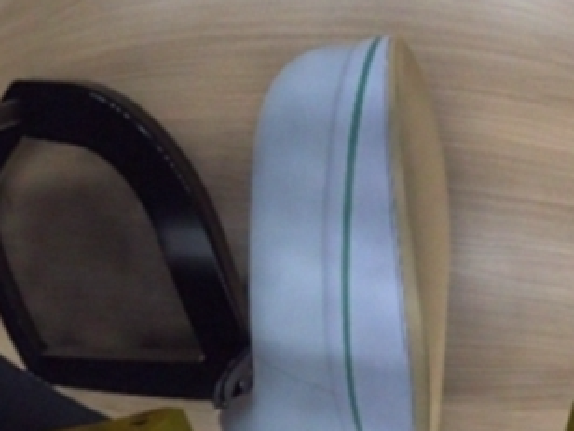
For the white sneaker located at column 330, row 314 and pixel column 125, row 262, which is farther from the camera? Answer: pixel column 125, row 262
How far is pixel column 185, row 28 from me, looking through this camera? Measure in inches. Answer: 7.9 inches
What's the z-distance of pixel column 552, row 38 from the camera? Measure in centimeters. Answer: 14.9 centimeters
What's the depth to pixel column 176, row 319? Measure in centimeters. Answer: 26.7 centimeters
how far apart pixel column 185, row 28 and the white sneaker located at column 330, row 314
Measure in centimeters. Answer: 16.6 centimeters
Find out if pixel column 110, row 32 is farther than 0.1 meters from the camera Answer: yes
